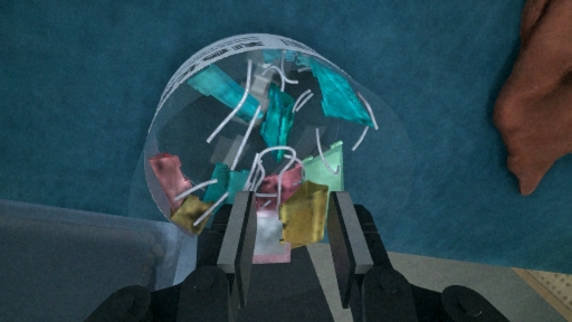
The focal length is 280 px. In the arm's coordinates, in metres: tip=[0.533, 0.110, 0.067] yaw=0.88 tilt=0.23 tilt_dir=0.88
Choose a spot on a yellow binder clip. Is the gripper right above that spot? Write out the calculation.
Yellow binder clip: pixel (312, 198)
Spot straight below the gripper: (268, 150)
Error right in the image: about 0.012 m
Error up in the image: about 0.000 m
Image right, in the arm's axes = (cos(yaw), sin(yaw)) = (cos(0.88), sin(0.88)) = (0.637, 0.771)
Image up, in the arm's axes = (-sin(yaw), cos(yaw)) = (-0.771, 0.637)
Move = error right * image right + error up * image up = 0.012 * (0.637, 0.771) + 0.000 * (-0.771, 0.637) = (0.008, 0.009) m
Target = tip + move = (0.533, 0.110) + (0.008, 0.009) = (0.541, 0.119) m
Distance to move = sqrt(0.008^2 + 0.009^2) = 0.012 m
Lined up (within 0.02 m)? 0.012 < 0.02, so yes
